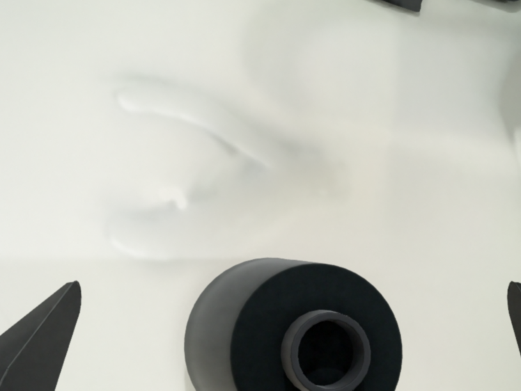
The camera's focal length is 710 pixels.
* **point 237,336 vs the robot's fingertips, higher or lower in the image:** lower
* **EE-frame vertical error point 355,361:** down: 4.8 centimeters
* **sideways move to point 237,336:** left: 1.7 centimeters
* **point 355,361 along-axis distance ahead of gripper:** 2.5 centimeters
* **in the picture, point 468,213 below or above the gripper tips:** above
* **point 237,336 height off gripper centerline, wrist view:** down: 4.2 centimeters
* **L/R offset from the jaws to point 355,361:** right: 1.6 centimeters
